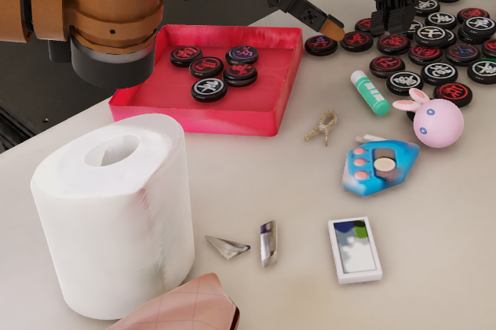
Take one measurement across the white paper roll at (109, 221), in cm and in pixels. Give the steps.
Physical span ≈ 11.1 cm
Edges: (47, 241), (189, 198)
Span in the image = √((189 − 47)² + (241 − 198)²) = 148 px
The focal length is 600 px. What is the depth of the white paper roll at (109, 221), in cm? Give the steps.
Depth = focal length × physical span ÷ span in the image = 600 × 11.1 ÷ 148 = 45.0 cm
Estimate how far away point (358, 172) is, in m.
0.59
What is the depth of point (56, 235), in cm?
44.2
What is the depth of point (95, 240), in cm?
43.6
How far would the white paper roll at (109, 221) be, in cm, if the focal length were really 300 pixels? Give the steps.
Depth = focal length × physical span ÷ span in the image = 300 × 11.1 ÷ 148 = 22.5 cm
